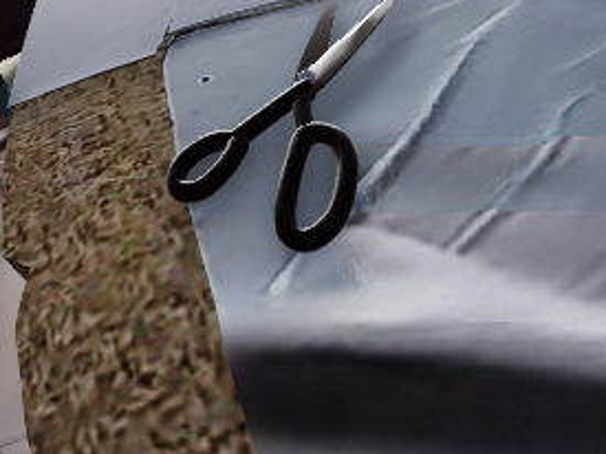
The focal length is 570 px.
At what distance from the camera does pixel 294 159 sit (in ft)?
1.035

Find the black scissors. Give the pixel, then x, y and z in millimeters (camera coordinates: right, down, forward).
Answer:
(239, 142), at (-38, -49, 334)

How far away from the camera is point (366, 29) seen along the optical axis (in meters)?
0.386

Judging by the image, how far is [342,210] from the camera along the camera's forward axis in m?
0.288

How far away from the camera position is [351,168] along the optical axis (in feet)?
0.997

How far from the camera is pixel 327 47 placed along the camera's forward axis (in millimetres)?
386

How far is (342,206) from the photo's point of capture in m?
0.289

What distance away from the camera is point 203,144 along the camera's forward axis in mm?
340

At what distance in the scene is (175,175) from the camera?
0.327 metres
